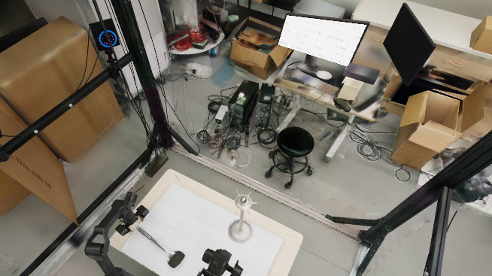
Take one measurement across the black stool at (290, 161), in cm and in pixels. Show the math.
True span ≈ 58.0 cm
Edges: (288, 190), (293, 126)
Span in the image = √((293 − 288)² + (190 − 126)²) = 64 px
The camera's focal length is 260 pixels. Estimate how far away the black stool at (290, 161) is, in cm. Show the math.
Depth = focal length × true span ÷ span in the image = 260 × 58.0 ÷ 64 = 235.6 cm
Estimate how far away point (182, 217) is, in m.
1.61
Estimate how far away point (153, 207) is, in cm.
164.0
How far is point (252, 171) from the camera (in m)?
2.57
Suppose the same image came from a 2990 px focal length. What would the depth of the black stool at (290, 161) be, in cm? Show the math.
Depth = focal length × true span ÷ span in the image = 2990 × 58.0 ÷ 64 = 2709.7 cm
